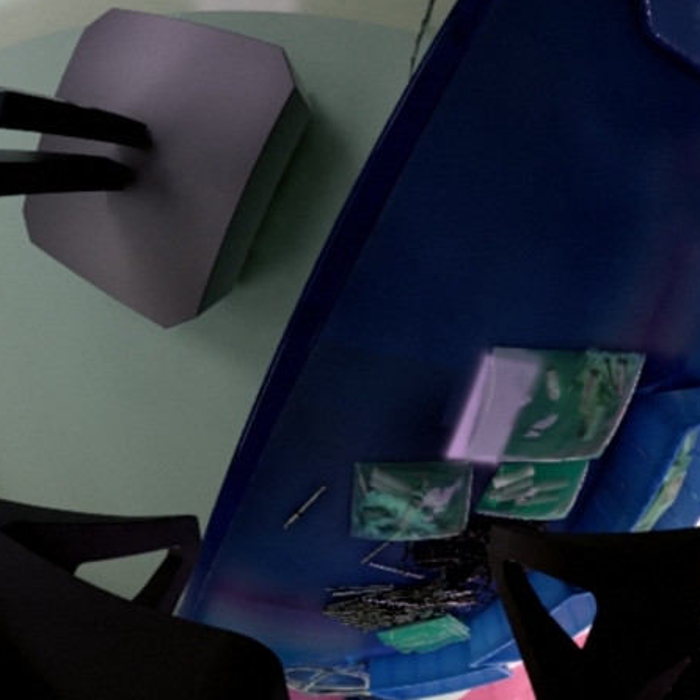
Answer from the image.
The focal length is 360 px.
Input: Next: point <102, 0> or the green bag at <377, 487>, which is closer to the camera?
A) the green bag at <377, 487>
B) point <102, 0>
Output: A
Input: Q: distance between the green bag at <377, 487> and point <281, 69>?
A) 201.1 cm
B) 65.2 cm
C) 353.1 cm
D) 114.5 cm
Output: B
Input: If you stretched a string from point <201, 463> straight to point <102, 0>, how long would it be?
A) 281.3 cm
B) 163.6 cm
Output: B
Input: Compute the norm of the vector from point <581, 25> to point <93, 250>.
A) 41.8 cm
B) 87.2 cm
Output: B
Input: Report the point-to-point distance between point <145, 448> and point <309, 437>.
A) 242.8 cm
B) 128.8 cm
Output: B
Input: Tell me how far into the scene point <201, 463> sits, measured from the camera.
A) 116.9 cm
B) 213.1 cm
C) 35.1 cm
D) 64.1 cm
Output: A
